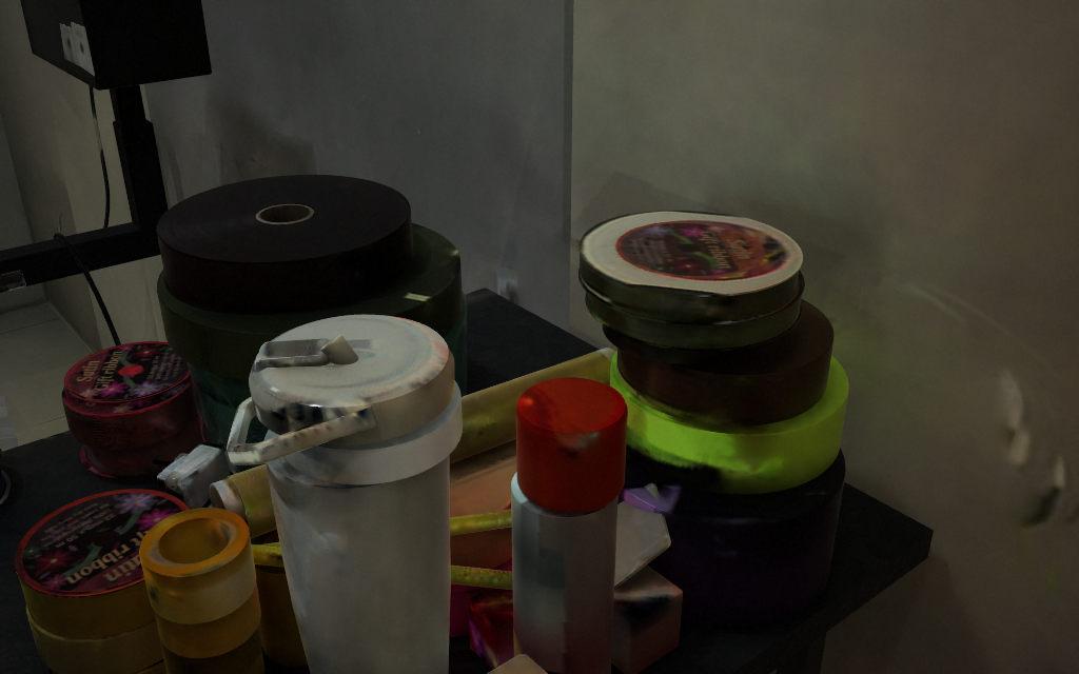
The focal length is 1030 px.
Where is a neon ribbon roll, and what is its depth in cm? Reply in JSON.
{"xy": [758, 455], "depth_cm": 61.6}
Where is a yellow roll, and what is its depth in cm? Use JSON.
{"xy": [188, 590], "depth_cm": 50.2}
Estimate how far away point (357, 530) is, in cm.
47.1
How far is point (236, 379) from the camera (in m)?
0.72
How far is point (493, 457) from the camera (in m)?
0.68
